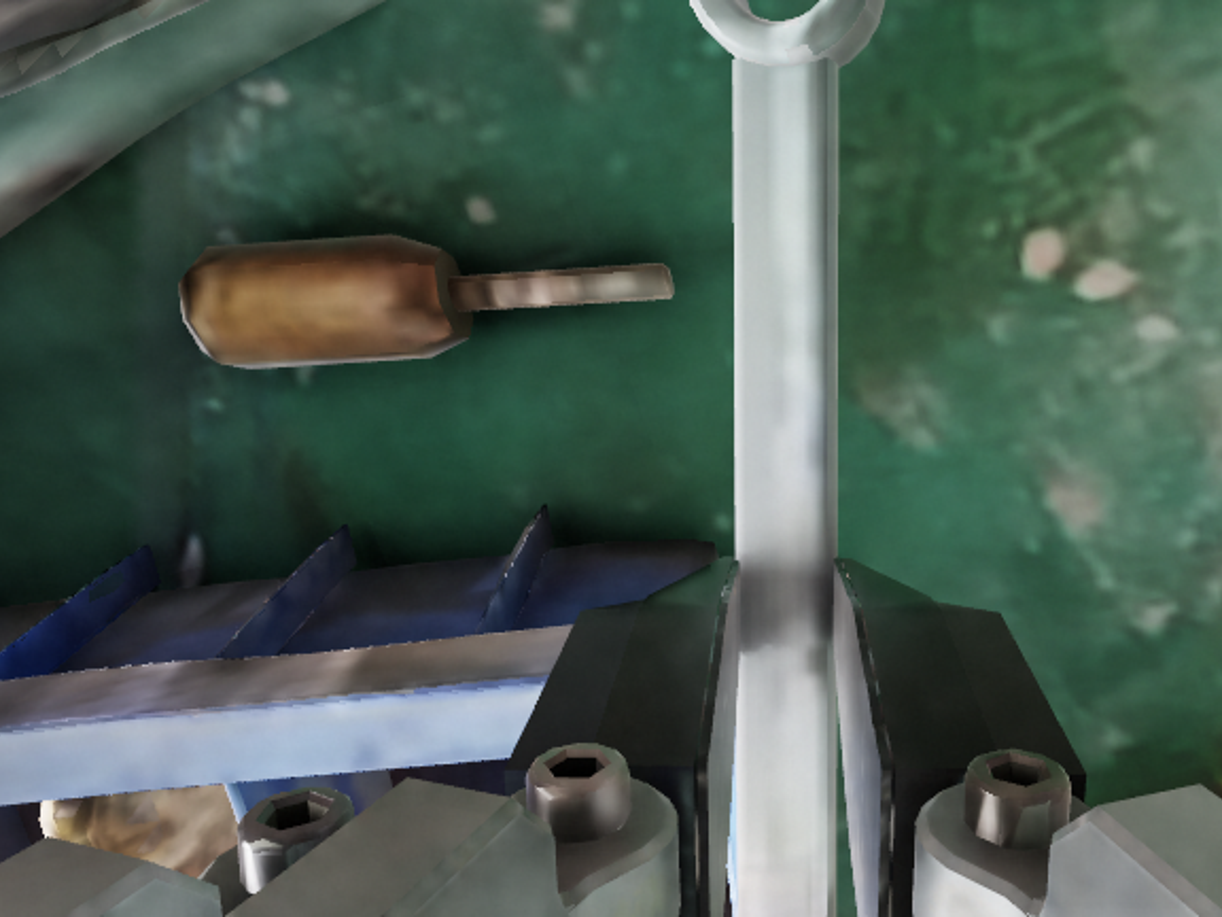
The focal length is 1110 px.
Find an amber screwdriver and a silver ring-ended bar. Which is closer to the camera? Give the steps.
Amber screwdriver: pixel (351, 315), depth ≈ 24.5 cm
Silver ring-ended bar: pixel (796, 442), depth ≈ 11.6 cm
Depths: 11.6 < 24.5
Closer to the camera: silver ring-ended bar
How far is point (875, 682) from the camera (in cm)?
7.5
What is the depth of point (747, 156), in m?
0.112
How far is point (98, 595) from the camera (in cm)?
26.9
